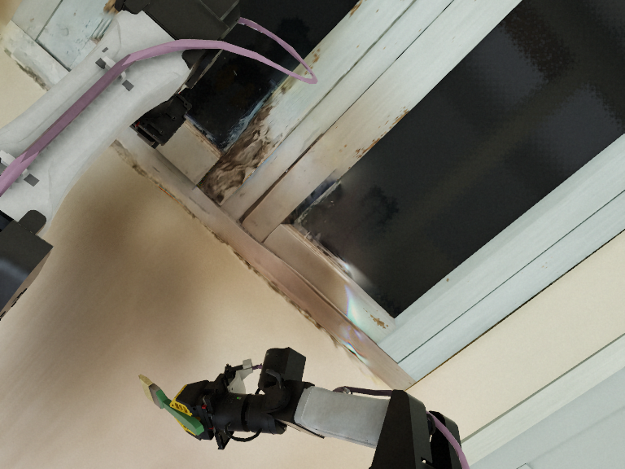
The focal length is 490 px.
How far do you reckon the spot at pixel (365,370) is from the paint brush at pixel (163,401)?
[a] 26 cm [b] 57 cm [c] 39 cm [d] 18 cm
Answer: c
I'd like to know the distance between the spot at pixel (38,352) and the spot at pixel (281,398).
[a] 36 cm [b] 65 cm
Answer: b
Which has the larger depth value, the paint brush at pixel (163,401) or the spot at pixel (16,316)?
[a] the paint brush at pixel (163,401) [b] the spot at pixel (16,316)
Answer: b
